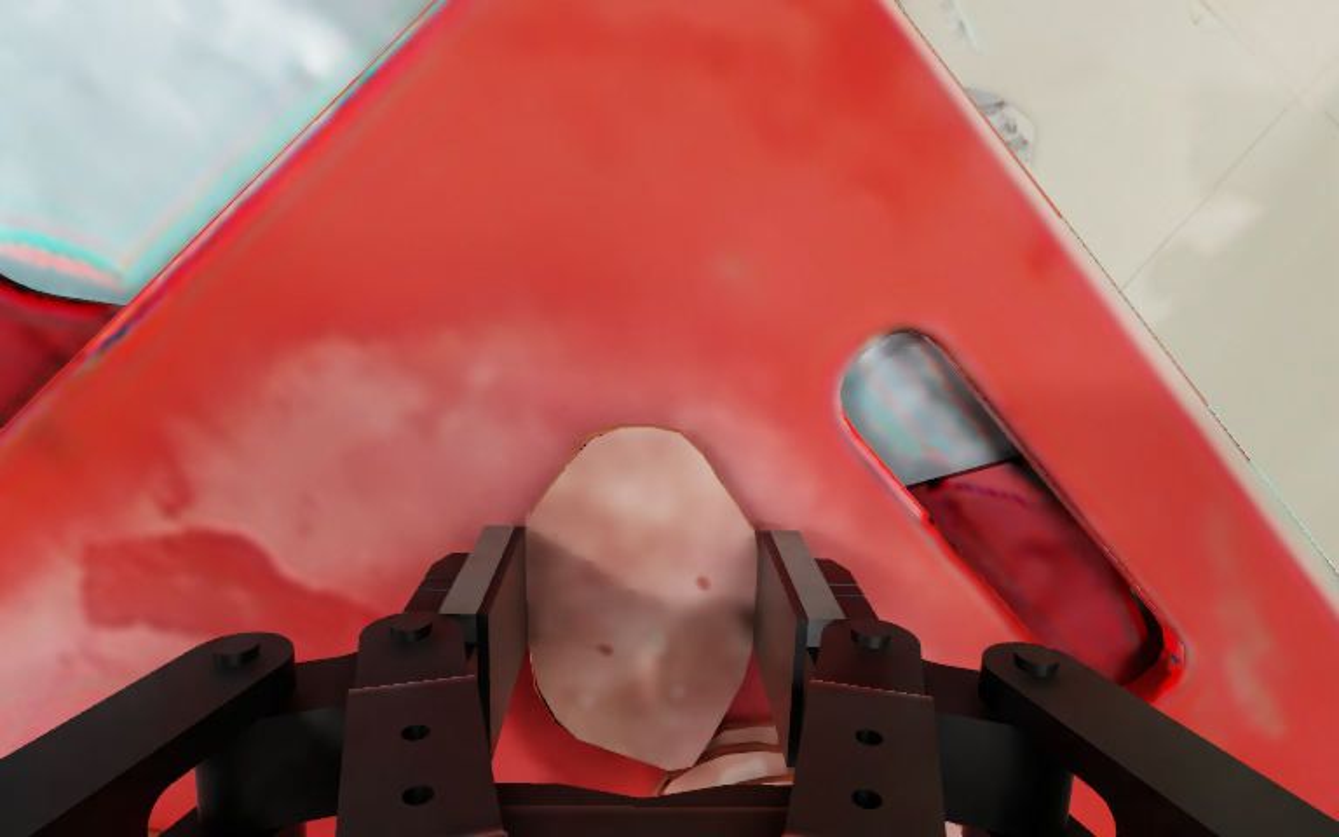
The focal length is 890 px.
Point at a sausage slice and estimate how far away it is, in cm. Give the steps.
Position in the image: (668, 640)
Edge pixels: (526, 597), (754, 597)
Size in the image = 754 − 526 = 228 px
Physical size ≈ 3.9 cm
Depth = focal length × physical size ÷ size in the image = 890 × 3.9 ÷ 228 = 15.2 cm
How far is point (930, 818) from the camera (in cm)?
7.0
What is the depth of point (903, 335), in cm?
16.5
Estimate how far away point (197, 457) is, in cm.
15.3
